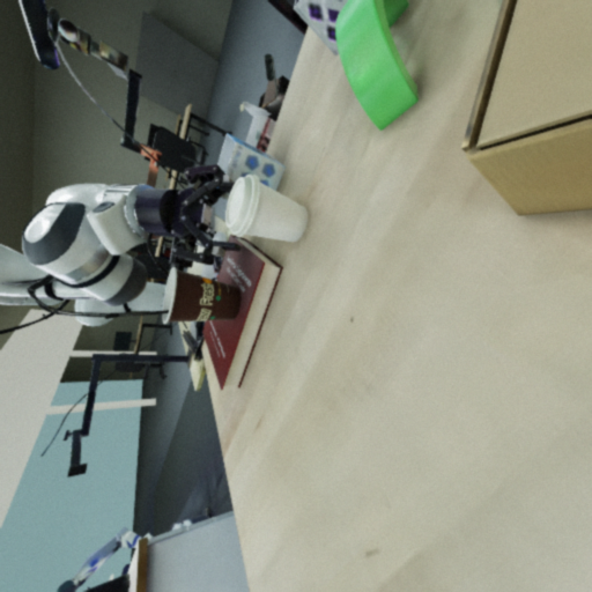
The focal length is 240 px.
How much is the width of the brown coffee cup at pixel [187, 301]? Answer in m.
0.071

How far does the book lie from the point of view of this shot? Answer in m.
0.421

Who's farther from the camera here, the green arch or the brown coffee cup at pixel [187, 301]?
brown coffee cup

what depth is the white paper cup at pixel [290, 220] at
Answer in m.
0.334

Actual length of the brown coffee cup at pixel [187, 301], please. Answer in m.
0.129

